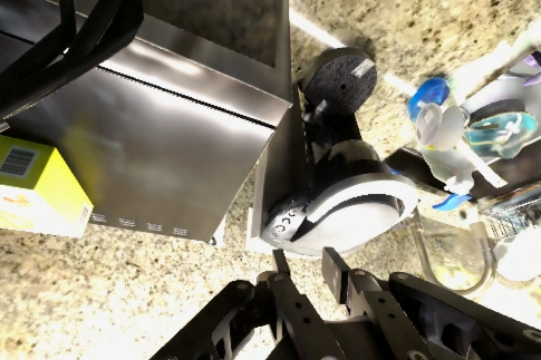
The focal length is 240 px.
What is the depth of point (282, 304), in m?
0.09
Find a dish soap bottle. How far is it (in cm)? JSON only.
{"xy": [440, 129], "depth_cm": 43.1}
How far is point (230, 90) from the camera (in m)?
0.18
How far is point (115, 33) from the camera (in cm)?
8.1
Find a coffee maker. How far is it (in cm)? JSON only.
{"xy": [331, 197], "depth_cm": 30.1}
